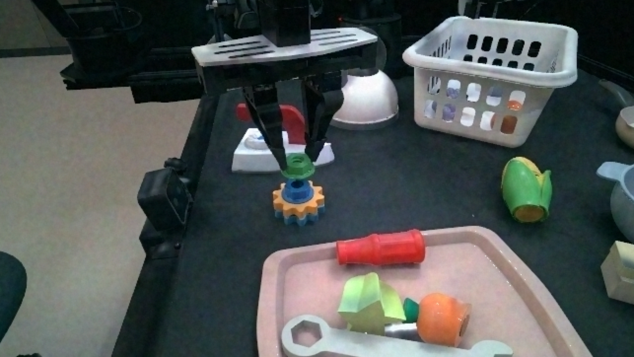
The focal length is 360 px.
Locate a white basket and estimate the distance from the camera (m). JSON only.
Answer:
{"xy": [425, 66], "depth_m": 0.443}

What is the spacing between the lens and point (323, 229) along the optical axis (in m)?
0.358

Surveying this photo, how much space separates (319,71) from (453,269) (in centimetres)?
20.5

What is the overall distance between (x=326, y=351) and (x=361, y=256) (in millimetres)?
85

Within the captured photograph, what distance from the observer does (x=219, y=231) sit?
0.359 meters

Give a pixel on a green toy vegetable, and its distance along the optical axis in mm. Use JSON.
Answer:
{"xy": [381, 302], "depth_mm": 240}

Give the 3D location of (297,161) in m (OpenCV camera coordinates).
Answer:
(-0.020, -0.017, 0.361)

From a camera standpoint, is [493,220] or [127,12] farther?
[127,12]

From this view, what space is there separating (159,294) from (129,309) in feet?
0.077

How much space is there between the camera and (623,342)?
25.6 cm

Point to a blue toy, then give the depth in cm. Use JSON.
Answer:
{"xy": [300, 192], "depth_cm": 35.8}

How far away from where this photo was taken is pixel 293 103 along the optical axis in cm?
61.2

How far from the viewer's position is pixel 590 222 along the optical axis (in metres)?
0.358

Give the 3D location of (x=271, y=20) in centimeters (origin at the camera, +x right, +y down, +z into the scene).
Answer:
(-3.5, -12.1, 27.4)

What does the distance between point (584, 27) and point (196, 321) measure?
35.26 inches

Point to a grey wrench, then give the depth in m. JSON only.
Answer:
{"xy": [391, 353], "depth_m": 0.238}

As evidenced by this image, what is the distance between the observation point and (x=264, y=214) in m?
0.379

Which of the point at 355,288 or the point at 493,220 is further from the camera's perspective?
the point at 493,220

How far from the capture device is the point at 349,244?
1.005 feet

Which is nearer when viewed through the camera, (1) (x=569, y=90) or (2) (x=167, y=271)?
(2) (x=167, y=271)

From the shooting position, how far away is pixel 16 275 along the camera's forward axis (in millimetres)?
666
